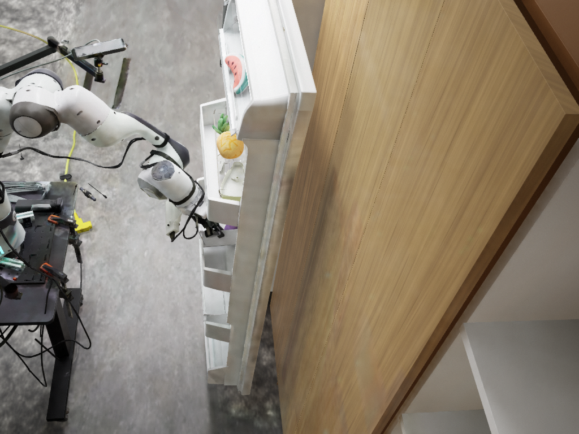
**How far is the refrigerator door seen at 260,100 from me, looking through this camera? Tell me briefly.**
Looks like 136 cm.

**Is the tall cupboard door seen at 363,140 in excess of 310 cm from the lens? (Y/N)**
N

**How far do you reckon the tall cupboard door seen at 363,140 is from the refrigerator door seen at 260,100? Answer in a sentence.**
They're about 25 cm apart.

**Tell me the distance from the camera to point 443,267. Answer in a sentence.**
It's about 89 cm away.

